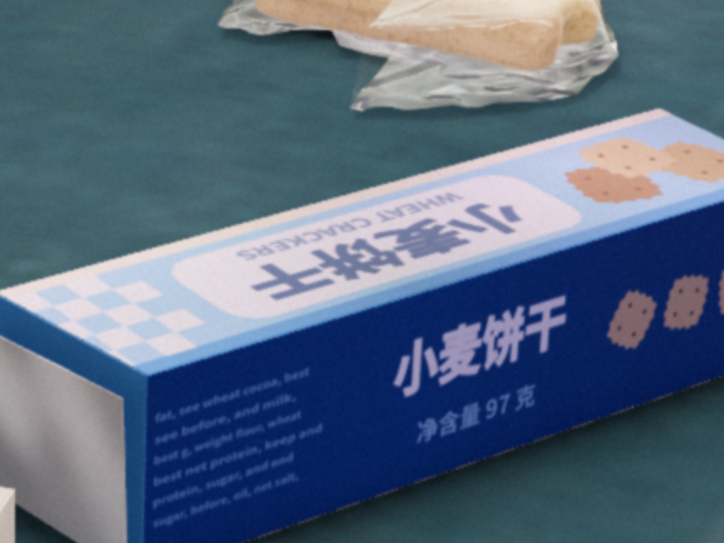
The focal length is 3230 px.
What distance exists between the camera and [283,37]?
1.04 meters

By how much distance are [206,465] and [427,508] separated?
0.06m

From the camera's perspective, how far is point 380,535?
0.73m

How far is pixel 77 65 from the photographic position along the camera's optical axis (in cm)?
100.3

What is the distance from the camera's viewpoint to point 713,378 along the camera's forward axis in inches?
31.90

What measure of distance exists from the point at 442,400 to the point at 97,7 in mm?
346

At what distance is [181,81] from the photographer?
994mm

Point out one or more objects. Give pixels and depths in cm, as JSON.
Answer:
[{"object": "blue cracker box", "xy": [412, 274], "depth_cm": 73.9}]

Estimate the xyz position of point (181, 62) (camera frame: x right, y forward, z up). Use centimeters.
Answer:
(-5.6, 101.0, 6.5)

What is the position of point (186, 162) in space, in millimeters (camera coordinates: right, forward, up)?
(-51, 932, 31)

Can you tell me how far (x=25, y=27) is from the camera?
103.4cm

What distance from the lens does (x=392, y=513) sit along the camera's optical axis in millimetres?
738

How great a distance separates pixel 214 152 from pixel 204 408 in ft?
0.82

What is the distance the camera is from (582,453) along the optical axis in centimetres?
77.1
